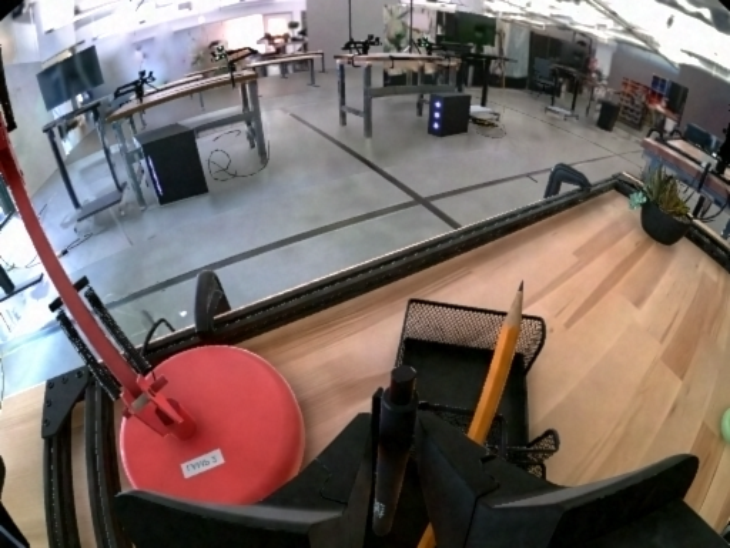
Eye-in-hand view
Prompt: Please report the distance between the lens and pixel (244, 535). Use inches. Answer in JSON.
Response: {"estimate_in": 1.0}

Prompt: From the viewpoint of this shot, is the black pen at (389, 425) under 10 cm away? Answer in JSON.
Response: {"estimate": true}

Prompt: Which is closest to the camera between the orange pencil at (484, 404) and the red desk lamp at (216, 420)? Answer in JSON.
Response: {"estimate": "orange pencil"}

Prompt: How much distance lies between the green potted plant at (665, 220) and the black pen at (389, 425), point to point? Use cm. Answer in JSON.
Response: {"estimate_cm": 53.9}

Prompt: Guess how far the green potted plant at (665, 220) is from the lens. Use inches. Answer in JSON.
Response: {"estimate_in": 13.4}

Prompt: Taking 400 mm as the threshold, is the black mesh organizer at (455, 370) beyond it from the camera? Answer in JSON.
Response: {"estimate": false}

